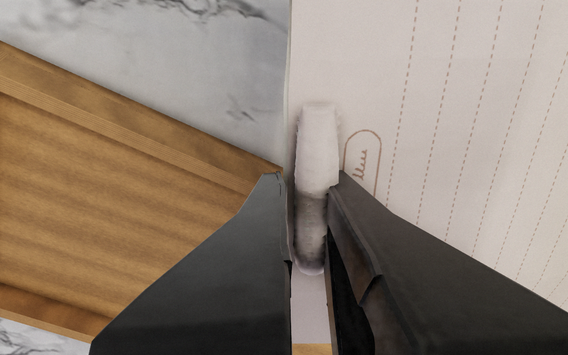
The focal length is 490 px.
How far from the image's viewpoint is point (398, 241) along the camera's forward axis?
7.5 cm

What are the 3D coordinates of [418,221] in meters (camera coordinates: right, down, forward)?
(0.035, 0.012, 0.129)

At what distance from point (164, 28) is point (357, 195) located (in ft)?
0.502

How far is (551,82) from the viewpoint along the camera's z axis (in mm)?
107

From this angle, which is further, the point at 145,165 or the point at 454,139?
the point at 145,165

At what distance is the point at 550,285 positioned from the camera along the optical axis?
5.93 inches

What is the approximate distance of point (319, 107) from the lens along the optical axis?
0.108m

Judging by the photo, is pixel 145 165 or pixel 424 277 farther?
pixel 145 165

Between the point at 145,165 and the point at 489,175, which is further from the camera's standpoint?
the point at 145,165

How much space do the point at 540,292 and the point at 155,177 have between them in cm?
18.2

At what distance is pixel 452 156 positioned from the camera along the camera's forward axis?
4.62 inches

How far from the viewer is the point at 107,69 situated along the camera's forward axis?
0.748 feet

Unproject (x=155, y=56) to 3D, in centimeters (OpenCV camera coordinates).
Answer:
(-5.9, -5.5, 22.4)

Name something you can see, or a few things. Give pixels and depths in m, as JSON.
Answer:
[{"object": "wooden tray wall", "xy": [196, 159], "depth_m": 0.227}]

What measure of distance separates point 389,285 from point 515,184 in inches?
3.02

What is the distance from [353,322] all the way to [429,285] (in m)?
0.046

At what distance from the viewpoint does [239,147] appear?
0.253 m

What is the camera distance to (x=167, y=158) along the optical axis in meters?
0.226
